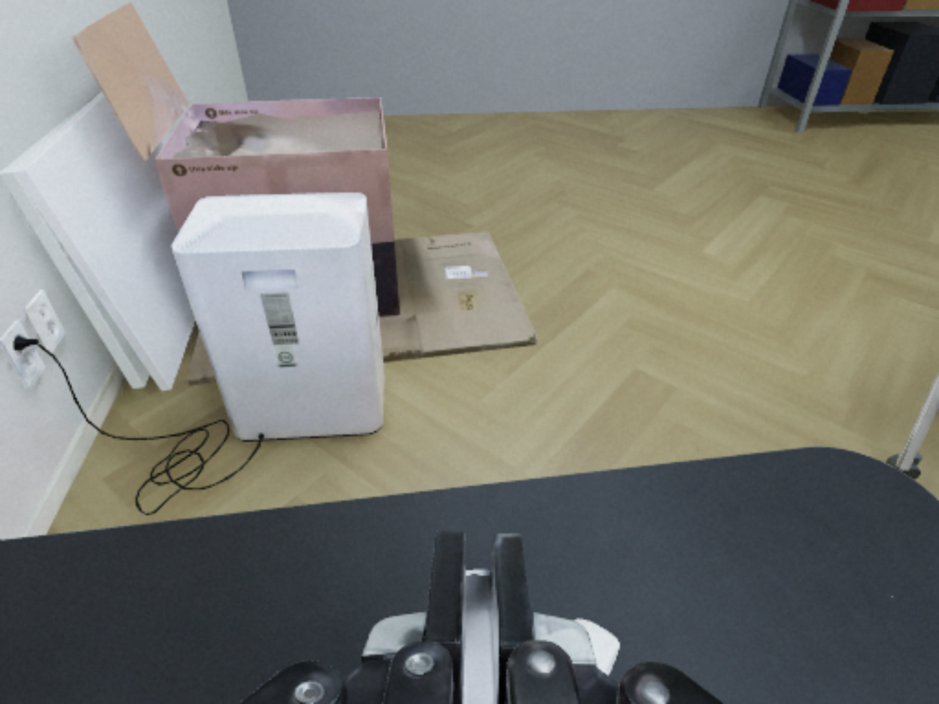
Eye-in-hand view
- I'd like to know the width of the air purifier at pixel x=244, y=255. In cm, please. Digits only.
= 35.3
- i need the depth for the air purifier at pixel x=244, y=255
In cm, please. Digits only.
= 110.4
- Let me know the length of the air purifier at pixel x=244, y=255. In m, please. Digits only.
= 0.545
